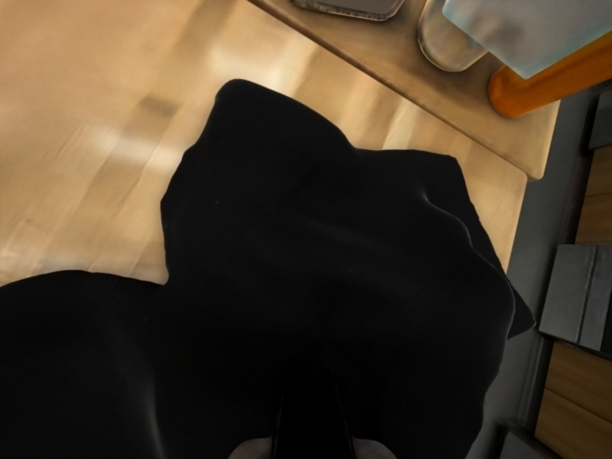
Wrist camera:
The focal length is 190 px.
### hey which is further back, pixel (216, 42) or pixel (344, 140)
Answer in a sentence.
Out of pixel (216, 42) and pixel (344, 140), the one further from the camera is pixel (216, 42).

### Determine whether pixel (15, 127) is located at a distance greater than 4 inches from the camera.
Yep

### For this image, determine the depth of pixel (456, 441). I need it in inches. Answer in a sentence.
Along the camera's viewing axis, pixel (456, 441) is 2.9 inches out.

